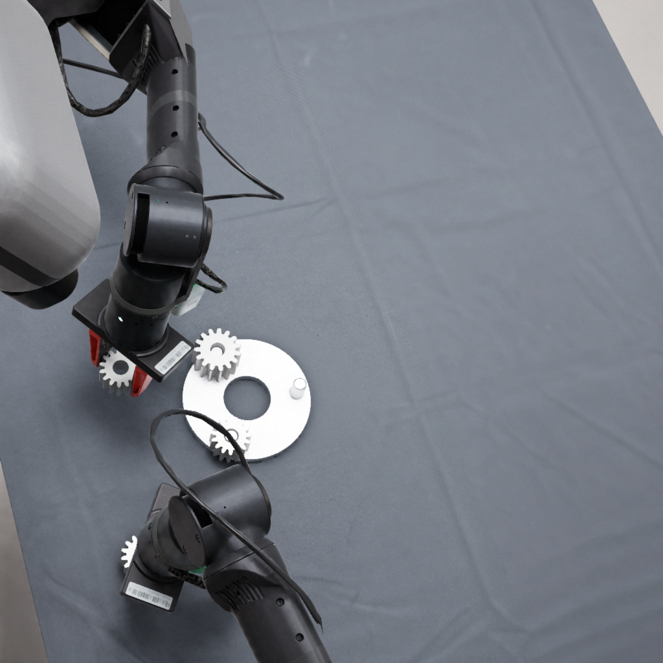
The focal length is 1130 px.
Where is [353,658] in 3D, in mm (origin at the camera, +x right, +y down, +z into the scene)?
(22, 325, 1124)

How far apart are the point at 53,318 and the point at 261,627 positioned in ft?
1.61

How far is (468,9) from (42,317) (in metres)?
0.70

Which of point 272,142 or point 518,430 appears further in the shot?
point 272,142

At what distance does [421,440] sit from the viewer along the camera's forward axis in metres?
1.23

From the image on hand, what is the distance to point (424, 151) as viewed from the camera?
139.3 cm

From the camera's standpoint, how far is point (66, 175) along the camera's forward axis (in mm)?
570

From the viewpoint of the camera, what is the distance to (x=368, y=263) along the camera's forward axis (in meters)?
1.31

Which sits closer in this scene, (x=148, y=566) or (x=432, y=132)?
(x=148, y=566)

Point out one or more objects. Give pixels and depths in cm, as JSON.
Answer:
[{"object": "gear", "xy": [211, 368], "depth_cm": 118.2}]

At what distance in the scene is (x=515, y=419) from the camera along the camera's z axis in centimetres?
126.3

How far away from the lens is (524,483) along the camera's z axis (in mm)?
1233

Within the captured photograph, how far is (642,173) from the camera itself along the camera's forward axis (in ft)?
4.71

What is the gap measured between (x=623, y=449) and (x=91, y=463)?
0.58 m

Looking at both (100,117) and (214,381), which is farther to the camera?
(100,117)

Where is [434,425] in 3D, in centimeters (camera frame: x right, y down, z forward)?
(11.4, 10.3, 124.4)

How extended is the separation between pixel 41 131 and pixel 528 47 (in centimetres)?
105.1

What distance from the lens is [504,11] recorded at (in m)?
1.51
